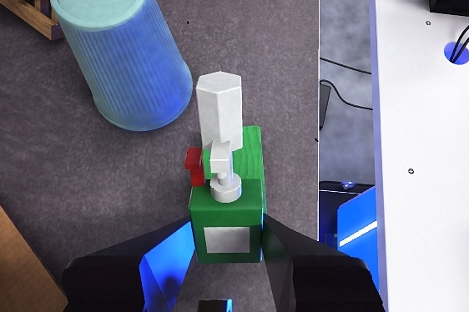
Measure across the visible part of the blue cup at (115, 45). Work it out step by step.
Real span: about 6.3 cm
Edge pixels: (77, 62), (165, 23)
Apparent span = sqrt((165 - 77)^2 + (62 - 23)^2) = 96 px
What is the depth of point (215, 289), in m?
0.247
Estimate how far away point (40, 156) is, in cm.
26.9
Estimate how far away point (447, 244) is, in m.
0.268
